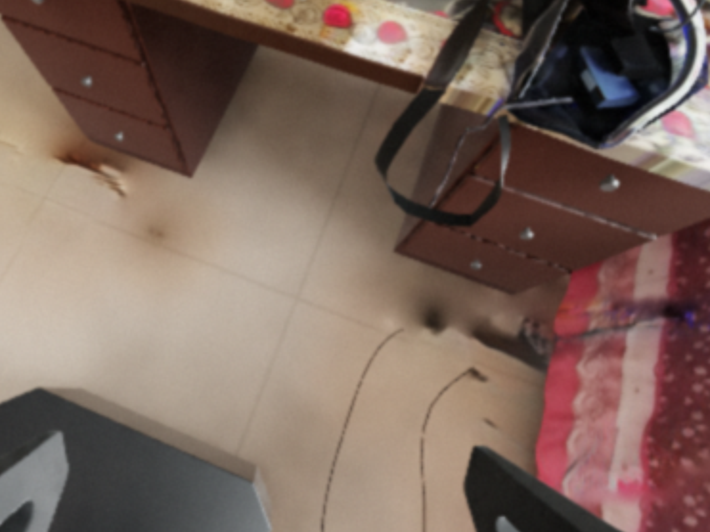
Q1. how far is it pixel (670, 209) to the blue block at pixel (601, 94)
A1. 0.344 m

Q2. how far is it pixel (485, 236) to pixel (598, 27)
A2. 0.518 m

Q3. how far is it pixel (180, 48) to pixel (171, 110)
A3. 0.135 m

Q4. how far is it pixel (163, 46) to pixel (123, 525)
A4. 0.943 m

Q5. Need the closer of pixel (123, 525) and the blue block at pixel (601, 94) to the camera.
A5. the blue block at pixel (601, 94)

Q6. Is it the case that pixel (171, 110) is closer to the camera than pixel (163, 46)?
A6. no

